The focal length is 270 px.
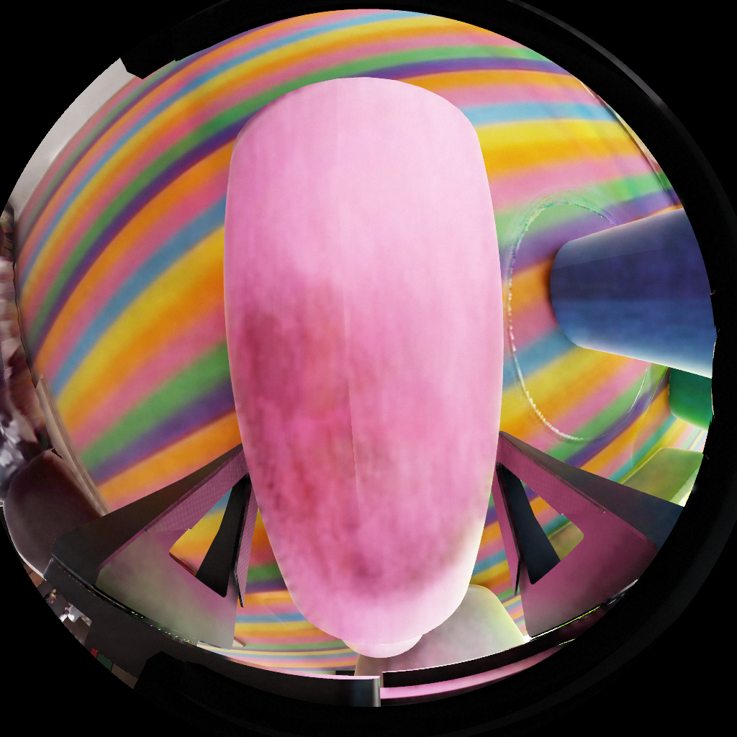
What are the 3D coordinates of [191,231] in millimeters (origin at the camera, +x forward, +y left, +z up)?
(131, 110, 85)

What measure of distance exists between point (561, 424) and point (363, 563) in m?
0.168

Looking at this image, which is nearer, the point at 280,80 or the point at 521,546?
the point at 521,546

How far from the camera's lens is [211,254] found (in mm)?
135

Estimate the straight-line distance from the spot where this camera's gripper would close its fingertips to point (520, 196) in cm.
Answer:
17.2

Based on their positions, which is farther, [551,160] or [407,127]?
[551,160]

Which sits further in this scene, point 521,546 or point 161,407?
point 161,407

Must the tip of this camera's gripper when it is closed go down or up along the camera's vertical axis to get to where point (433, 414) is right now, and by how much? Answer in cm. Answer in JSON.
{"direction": "up", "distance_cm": 2.3}

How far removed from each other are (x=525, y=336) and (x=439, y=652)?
0.707ft

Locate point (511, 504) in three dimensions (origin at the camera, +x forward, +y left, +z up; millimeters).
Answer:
(81, -51, -49)

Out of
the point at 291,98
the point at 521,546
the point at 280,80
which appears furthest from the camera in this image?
the point at 280,80

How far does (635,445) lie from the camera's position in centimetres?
16.5

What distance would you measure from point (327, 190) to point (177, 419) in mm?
176

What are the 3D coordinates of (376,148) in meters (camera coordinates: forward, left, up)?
(0.044, -0.002, 0.045)

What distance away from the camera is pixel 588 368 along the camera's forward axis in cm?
15.1

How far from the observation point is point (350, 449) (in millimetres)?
54

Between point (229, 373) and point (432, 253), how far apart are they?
13.8 cm

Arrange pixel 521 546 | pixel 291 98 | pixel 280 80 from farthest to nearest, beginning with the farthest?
pixel 280 80 → pixel 521 546 → pixel 291 98

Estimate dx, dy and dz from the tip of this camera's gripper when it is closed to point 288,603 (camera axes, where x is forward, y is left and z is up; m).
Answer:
(0.089, 0.079, -0.194)

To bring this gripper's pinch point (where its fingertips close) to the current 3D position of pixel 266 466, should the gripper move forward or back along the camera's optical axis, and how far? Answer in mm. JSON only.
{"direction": "back", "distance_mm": 35}

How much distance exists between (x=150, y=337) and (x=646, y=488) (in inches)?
16.33

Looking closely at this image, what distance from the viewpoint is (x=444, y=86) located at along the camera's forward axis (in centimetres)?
11.6

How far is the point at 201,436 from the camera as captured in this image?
0.155 meters

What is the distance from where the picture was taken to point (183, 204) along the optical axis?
12.7 cm

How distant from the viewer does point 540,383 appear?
152 millimetres

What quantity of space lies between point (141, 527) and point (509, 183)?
22.4 centimetres

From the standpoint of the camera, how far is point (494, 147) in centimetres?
12.4
